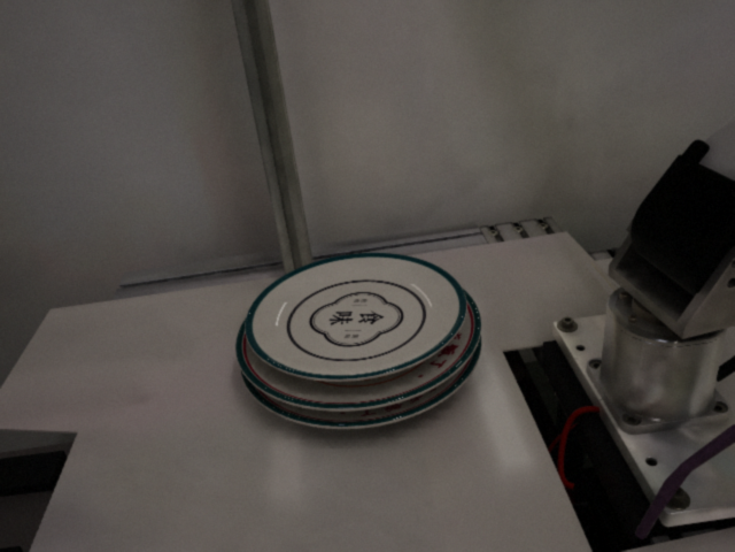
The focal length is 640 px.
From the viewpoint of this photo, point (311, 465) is 47 centimetres away.
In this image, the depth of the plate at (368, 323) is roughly 53 centimetres.
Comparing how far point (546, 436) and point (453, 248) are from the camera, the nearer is point (546, 436).
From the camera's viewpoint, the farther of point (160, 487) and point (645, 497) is point (160, 487).
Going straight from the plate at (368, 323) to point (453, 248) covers 23 centimetres.
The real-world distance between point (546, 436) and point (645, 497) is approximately 14 centimetres.
